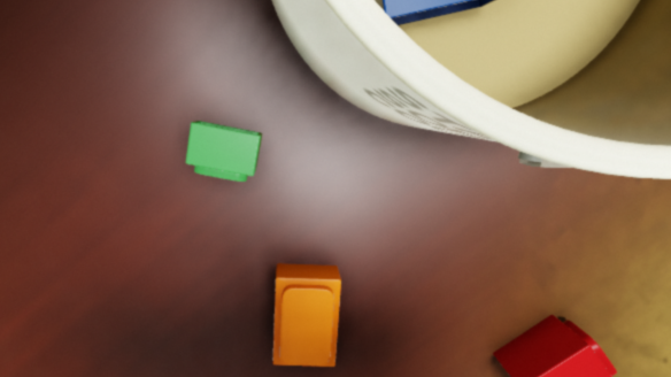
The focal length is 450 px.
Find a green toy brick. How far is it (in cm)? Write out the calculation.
Location: (230, 153)
Opposite edges: (187, 145), (258, 158)
Span in the image = √((258 − 187)² + (158 − 145)²) = 72 px
True span ≈ 3.2 cm
Distance = focal length × true span ÷ span in the image = 450 × 3.2 ÷ 72 = 20.0 cm
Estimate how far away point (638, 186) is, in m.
0.225
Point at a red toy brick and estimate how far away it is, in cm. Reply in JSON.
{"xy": [579, 367], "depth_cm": 21.5}
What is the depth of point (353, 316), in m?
0.242
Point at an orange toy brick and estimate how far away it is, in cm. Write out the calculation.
Location: (303, 322)
Opposite edges: (305, 365), (308, 264)
Span in the image = √((308 − 305)² + (365 − 264)²) = 101 px
True span ≈ 4.9 cm
Distance = focal length × true span ÷ span in the image = 450 × 4.9 ÷ 101 = 21.8 cm
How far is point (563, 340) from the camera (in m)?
0.223
